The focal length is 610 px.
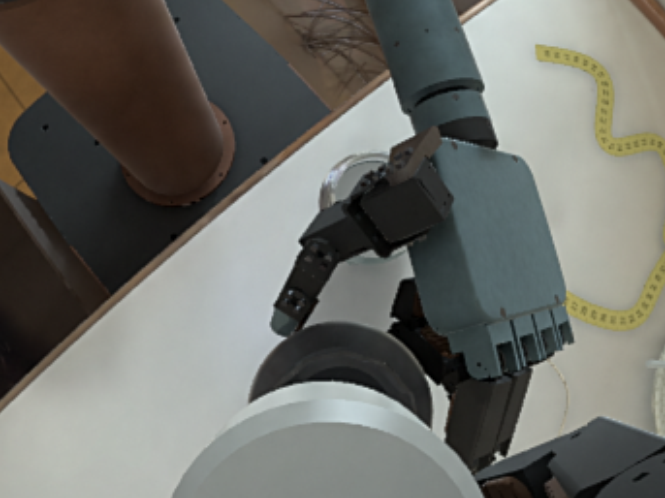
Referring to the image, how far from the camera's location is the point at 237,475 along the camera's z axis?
108mm

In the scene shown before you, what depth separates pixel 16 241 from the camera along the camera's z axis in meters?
1.139

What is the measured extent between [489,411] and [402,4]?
0.705 feet

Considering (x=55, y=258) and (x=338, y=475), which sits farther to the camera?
(x=55, y=258)

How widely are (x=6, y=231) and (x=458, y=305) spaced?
1.068m

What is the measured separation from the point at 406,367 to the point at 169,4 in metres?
0.944

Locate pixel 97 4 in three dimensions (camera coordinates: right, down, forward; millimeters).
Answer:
(-183, -198, 440)

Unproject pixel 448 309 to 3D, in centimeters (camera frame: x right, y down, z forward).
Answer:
(5.2, 2.6, 26.9)

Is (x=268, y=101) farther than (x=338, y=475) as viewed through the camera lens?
Yes

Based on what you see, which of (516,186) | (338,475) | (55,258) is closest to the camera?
(338,475)

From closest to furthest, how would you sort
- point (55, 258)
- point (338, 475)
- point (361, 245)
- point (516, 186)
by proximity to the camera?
point (338, 475)
point (361, 245)
point (516, 186)
point (55, 258)

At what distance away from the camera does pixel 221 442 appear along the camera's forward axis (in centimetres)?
11.2

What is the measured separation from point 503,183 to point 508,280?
57 mm

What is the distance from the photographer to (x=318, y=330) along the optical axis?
0.292 meters

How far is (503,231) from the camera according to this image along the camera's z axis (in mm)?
296

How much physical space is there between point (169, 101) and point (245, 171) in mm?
312

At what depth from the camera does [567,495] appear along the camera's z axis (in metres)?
0.079

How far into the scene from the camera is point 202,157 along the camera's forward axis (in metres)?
0.868

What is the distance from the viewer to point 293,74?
0.999 m

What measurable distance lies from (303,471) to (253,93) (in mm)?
941

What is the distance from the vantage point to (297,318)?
310 millimetres

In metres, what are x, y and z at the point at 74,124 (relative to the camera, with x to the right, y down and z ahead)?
(-0.439, -0.220, 0.979)

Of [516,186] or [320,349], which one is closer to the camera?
[320,349]
